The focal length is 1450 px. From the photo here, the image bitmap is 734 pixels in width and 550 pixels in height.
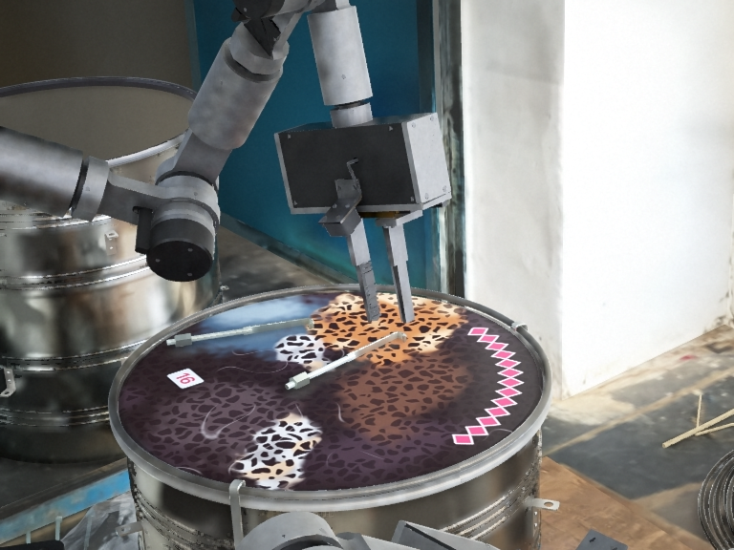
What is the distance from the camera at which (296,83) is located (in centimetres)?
255.4

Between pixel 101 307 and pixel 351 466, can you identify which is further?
pixel 101 307

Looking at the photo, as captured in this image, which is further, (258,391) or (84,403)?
(84,403)

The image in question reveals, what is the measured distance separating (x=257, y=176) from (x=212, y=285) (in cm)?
58.5

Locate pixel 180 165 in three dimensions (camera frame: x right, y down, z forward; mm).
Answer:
(-180, -105, 1393)

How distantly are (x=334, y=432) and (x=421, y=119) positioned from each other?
285 millimetres

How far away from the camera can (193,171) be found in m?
1.399

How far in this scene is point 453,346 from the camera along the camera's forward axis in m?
1.422

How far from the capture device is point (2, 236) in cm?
199.5

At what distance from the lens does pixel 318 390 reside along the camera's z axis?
4.437 ft

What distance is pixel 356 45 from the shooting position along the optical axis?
4.142 feet

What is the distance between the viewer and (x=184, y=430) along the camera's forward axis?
1.296 meters

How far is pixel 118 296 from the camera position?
205.4 cm

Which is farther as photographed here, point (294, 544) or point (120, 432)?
point (120, 432)

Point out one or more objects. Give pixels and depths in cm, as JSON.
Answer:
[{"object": "white rod", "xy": [302, 379], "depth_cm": 135.6}]

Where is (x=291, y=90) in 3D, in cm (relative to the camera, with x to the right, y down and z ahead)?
(-13.5, -32.9, 257.6)

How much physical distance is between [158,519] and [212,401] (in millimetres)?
121

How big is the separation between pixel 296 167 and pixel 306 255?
4.490 ft
